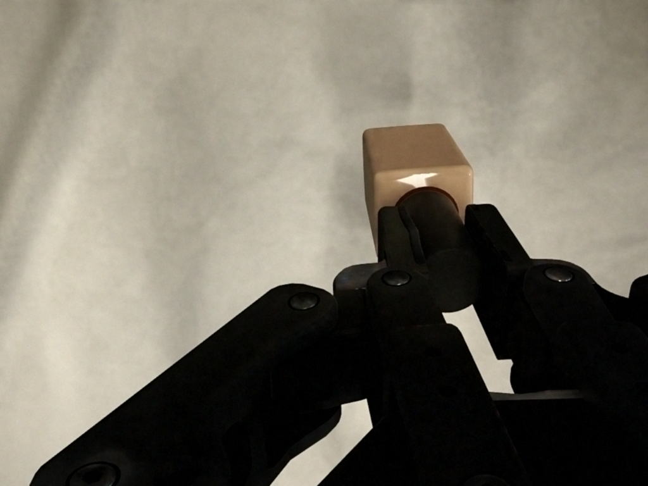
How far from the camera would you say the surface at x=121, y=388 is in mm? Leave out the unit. 312
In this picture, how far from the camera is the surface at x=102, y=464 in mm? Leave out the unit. 86
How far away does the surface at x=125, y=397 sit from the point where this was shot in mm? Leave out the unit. 314
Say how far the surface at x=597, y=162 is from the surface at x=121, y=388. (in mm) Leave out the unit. 229
